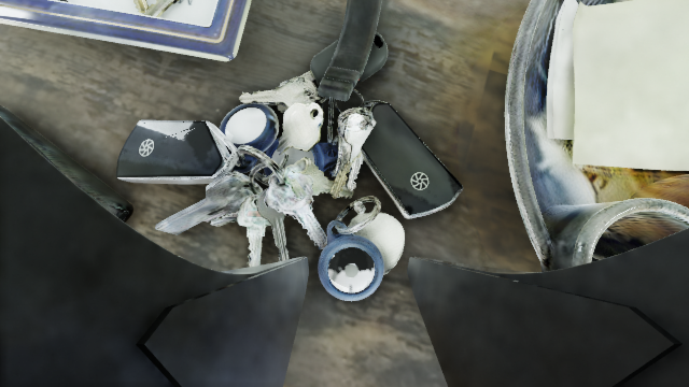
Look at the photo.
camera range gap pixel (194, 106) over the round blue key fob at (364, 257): 2.4 cm
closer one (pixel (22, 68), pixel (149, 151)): pixel (149, 151)
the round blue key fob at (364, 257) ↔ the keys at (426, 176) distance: 5.8 cm
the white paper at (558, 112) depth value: 12.6 cm
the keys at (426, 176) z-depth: 12.5 cm
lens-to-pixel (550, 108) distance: 12.7 cm
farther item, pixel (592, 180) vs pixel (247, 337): pixel (592, 180)
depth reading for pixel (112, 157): 13.8 cm
